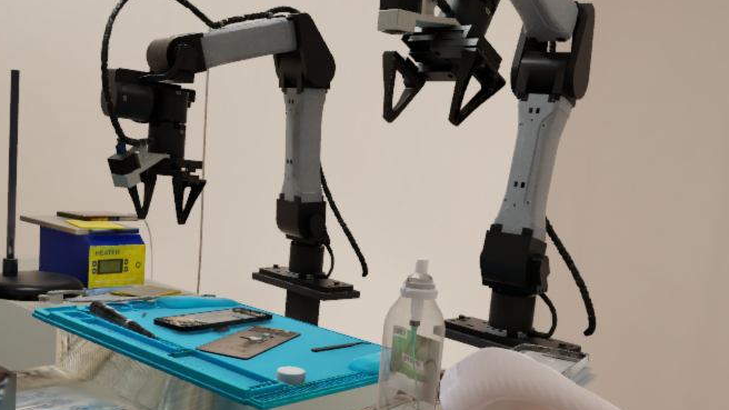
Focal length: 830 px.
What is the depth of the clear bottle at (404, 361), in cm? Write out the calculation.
Physical size ≈ 5.9 cm
Edge pixels: (380, 359), (441, 365)
Apparent size = √((441 - 380)² + (365 - 359)²) = 61 px
Distance = focal length × physical size / apparent size = 830 × 5.9 / 61 = 80.3 cm
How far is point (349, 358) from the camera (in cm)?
102.7
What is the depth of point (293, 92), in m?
1.416
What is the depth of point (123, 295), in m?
1.250
